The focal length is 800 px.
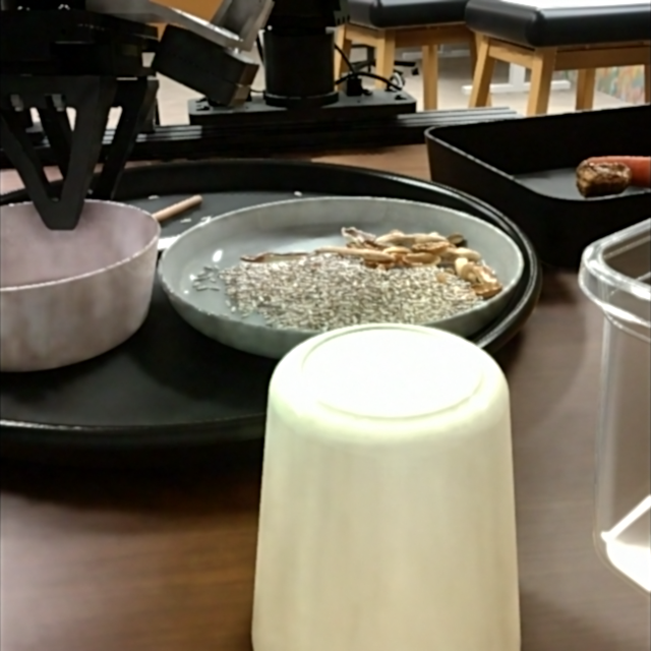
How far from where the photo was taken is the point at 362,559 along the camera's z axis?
17.7 centimetres

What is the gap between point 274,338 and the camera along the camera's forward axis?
33.5cm

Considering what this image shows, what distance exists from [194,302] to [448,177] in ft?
0.73

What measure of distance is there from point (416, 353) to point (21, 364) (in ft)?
0.70

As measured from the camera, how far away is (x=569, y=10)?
1.59 meters

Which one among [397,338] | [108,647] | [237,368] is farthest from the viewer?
[237,368]

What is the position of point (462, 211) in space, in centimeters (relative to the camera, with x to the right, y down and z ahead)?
(8.6, -7.2, 50.0)

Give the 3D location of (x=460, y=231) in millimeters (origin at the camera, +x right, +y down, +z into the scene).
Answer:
(78, -54, 460)

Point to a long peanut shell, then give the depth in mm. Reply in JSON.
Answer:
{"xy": [369, 255], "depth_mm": 439}

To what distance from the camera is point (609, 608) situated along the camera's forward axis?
0.764 feet

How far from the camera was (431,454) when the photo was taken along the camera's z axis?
0.17 m

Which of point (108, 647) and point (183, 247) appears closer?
point (108, 647)

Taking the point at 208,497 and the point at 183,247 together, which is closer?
the point at 208,497

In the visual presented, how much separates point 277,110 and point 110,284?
1.251ft

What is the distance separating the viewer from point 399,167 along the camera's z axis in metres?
0.65

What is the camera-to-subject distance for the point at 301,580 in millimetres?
188

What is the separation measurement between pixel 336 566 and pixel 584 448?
0.16m

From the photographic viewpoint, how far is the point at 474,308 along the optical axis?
346 millimetres
